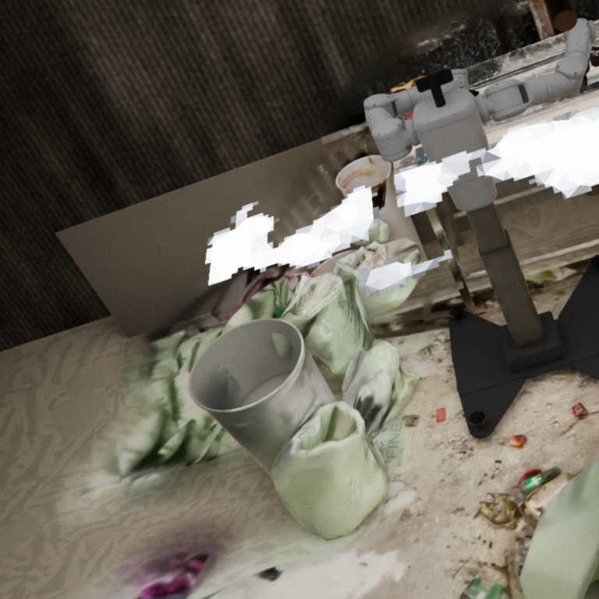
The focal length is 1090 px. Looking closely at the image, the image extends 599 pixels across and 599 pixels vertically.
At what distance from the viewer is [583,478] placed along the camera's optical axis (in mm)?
3451

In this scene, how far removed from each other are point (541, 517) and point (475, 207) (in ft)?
3.589

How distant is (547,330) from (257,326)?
3.760 ft

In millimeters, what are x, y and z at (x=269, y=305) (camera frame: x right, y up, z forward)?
(-127, -25, 4637)

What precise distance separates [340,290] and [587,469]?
133.9 centimetres

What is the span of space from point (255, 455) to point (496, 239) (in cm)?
125.3

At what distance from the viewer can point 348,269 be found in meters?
4.547

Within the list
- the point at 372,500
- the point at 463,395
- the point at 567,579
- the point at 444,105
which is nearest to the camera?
the point at 567,579

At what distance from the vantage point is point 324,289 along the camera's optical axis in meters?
4.486

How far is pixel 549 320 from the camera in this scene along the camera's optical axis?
4330 mm

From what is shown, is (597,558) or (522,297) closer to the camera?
(597,558)

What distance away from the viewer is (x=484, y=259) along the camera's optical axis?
4.005 metres

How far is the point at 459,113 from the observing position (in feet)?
11.793

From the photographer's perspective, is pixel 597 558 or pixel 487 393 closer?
pixel 597 558

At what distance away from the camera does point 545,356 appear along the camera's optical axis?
425.1 cm

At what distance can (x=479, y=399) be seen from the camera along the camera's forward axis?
4283 millimetres

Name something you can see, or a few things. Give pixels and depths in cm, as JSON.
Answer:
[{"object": "grey plastic bucket", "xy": [235, 387], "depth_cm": 447.5}, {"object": "crumpled green sack", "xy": [380, 381], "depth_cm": 437.3}, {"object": "light green sack", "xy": [327, 473], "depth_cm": 399.5}, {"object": "crumpled brown wrapper", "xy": [501, 504], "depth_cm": 388.9}]

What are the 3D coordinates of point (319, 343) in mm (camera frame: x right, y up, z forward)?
(81, -180, 4468)
